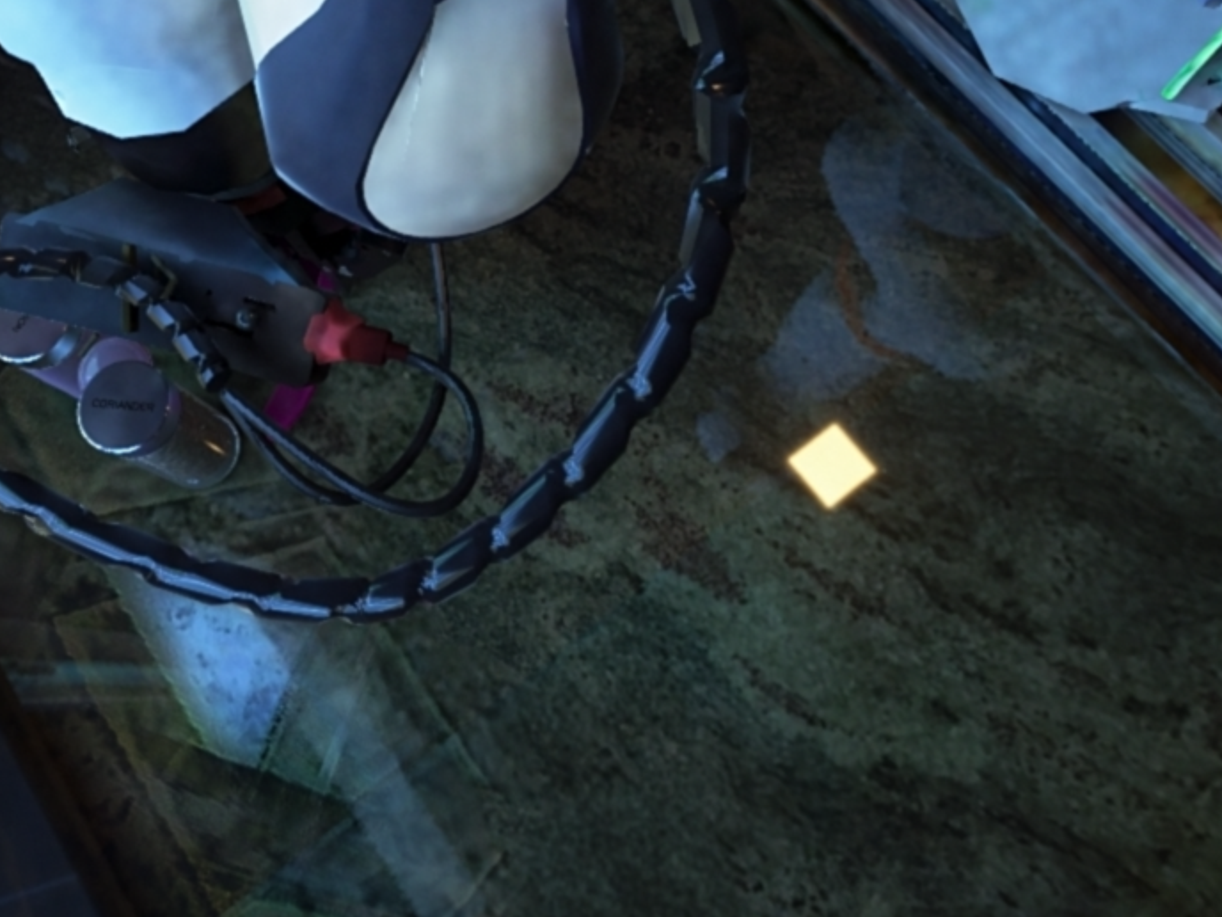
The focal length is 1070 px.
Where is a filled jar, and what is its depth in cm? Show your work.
Pixel: (199, 462)
Edges: (168, 479), (211, 407)
Span in the image = √((211 - 168)² + (479 - 407)²) = 84 px
Actual span ≈ 4.1 cm
Depth = focal length · actual span / span in the image = 1070 · 4.1 / 84 = 52.2 cm
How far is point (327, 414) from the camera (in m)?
0.572
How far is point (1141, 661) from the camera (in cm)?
50.1
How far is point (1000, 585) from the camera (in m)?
0.516
